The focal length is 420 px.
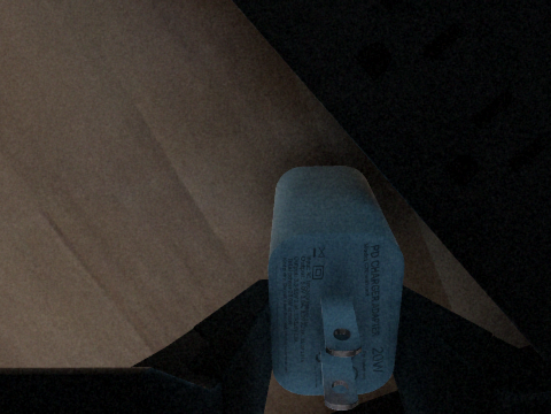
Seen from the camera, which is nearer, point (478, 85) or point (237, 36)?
point (478, 85)

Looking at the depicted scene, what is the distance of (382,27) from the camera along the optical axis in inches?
3.14

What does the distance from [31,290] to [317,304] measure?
11.8 cm

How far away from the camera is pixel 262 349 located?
0.277 ft

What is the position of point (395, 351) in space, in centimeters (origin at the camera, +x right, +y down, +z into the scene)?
(2.7, 3.2, 9.2)

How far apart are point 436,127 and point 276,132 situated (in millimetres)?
55

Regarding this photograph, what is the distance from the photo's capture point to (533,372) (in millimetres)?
60

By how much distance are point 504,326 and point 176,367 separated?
141mm

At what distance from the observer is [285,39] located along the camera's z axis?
0.082m

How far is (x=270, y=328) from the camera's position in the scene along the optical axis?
9.3 centimetres

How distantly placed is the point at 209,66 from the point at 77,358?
0.124m

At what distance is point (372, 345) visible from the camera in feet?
0.300

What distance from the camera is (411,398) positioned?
0.085m

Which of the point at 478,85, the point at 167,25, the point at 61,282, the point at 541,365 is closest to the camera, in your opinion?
the point at 541,365

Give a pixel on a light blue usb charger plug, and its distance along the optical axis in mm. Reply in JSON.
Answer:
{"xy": [343, 280], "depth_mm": 85}

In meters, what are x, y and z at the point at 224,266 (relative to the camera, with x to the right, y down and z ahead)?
(-0.018, 0.021, 0.149)

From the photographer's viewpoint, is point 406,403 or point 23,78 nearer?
point 406,403

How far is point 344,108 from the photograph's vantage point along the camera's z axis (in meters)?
0.085
